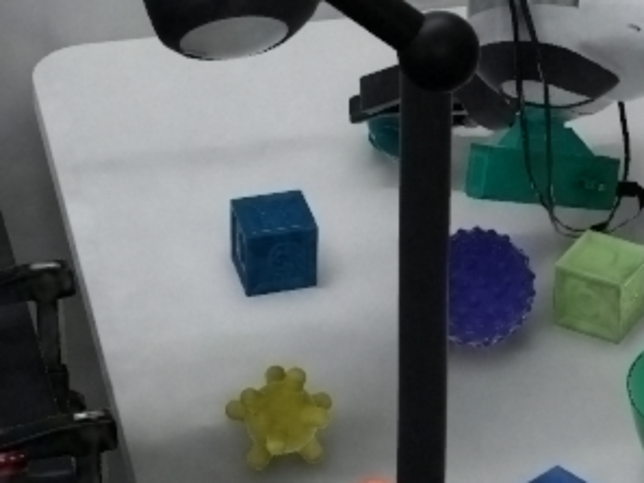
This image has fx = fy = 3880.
lens-to-dark blue block at 287,252 distance (feet)	9
more distant: the point at 417,354 or the yellow spiky toy at 276,425	yellow spiky toy at 276,425
shallower of the light green block at 619,297 and the point at 183,22	point at 183,22
the point at 243,360 depth estimate (feet)	9
